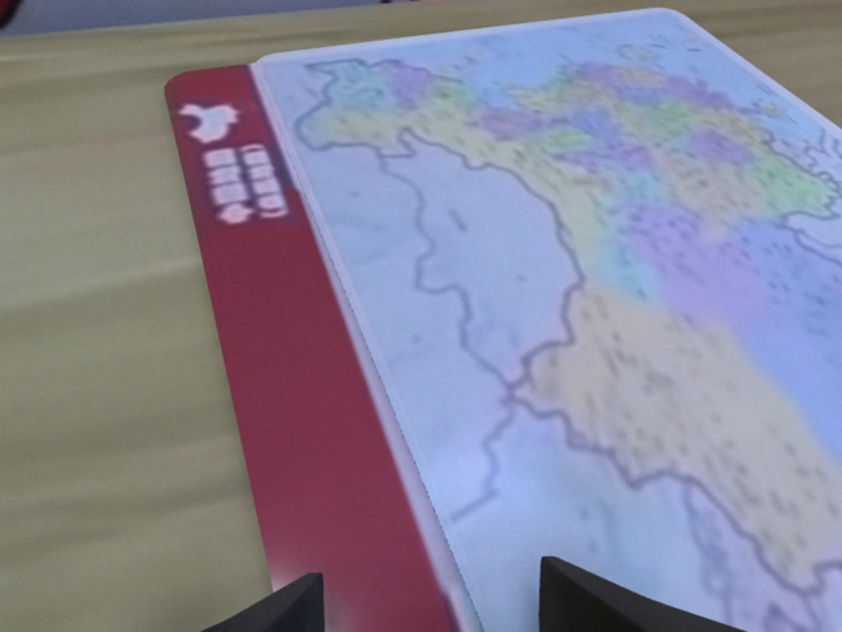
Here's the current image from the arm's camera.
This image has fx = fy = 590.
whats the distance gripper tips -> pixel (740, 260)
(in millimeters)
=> 148 mm.
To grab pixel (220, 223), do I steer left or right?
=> Left.
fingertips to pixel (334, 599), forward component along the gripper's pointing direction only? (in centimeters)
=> 1.1 cm.
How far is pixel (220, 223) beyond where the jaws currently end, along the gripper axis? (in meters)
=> 0.089 m.
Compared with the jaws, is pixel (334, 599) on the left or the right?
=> Left.
